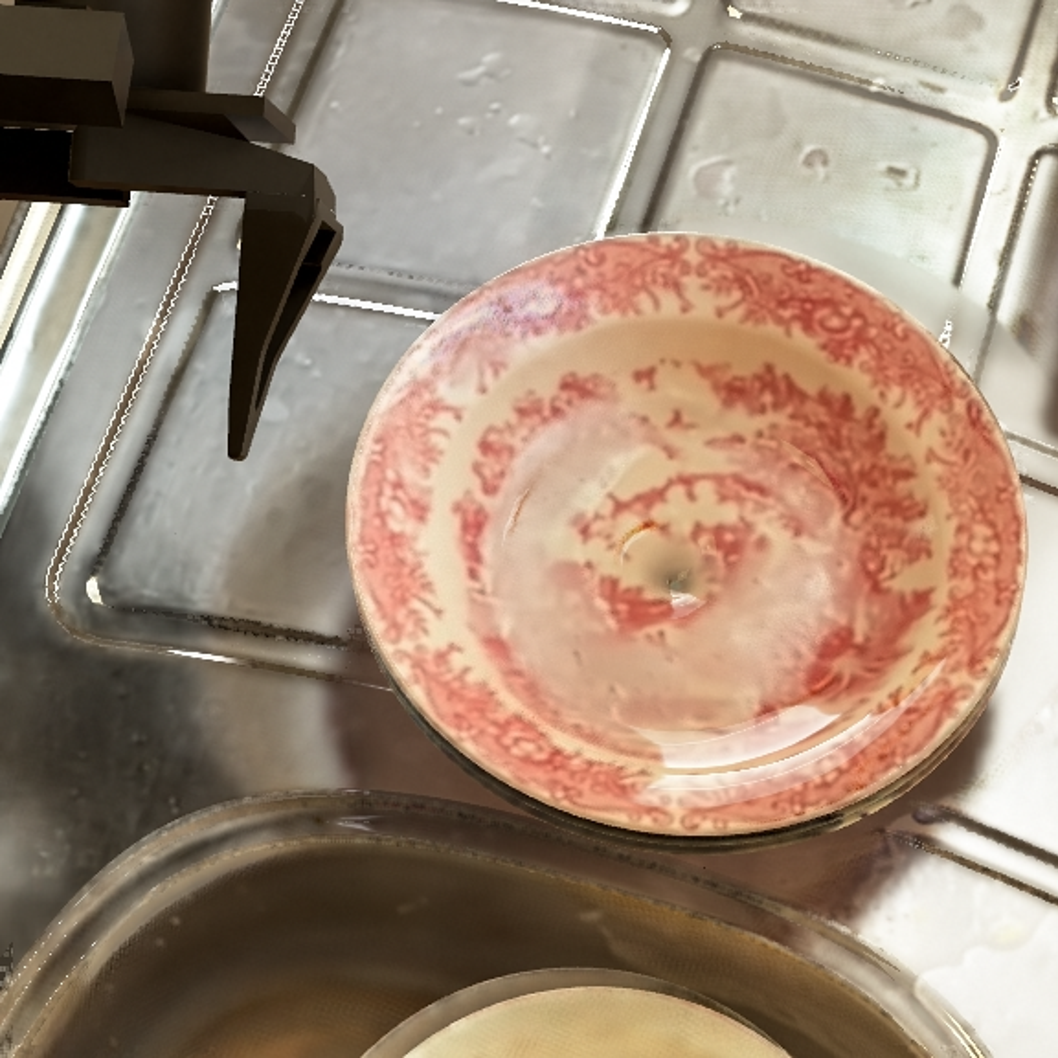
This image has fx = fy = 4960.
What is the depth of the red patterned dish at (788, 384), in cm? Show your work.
Actual size ~ 22.9 cm
Opposite edges: (345, 533), (1028, 533)
Apparent size = 1028 - 345 = 683 px
Distance from the camera = focal length * actual size / apparent size = 4960 * 22.9 / 683 = 166.3 cm
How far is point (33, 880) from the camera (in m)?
1.649
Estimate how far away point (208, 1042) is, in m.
1.716
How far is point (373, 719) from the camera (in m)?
1.686
